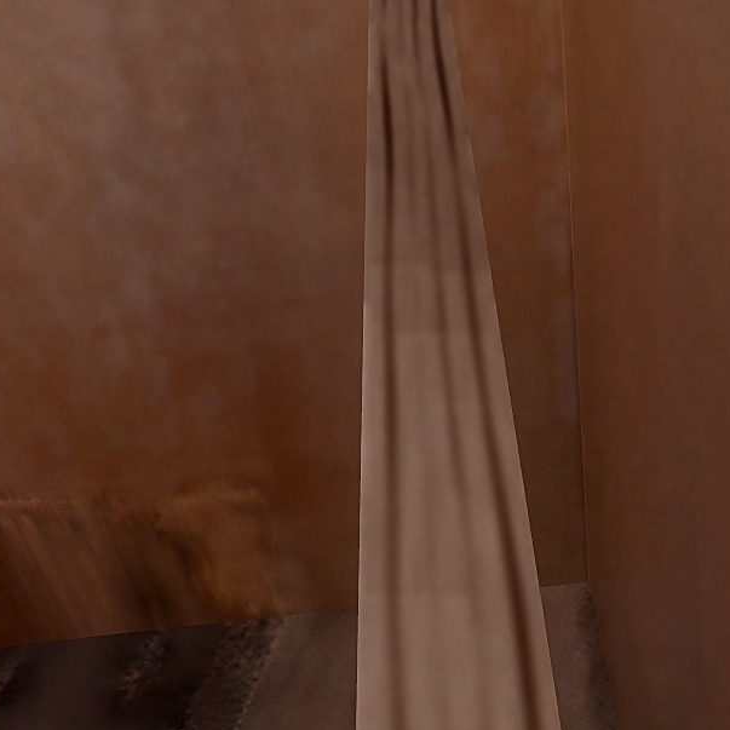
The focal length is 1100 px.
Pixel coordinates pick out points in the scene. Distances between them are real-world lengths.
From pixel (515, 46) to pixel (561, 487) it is 17.3 centimeters.
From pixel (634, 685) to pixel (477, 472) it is 23.7 centimeters.
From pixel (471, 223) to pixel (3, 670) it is 38.4 centimeters.
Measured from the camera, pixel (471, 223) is 15.4 centimeters away.
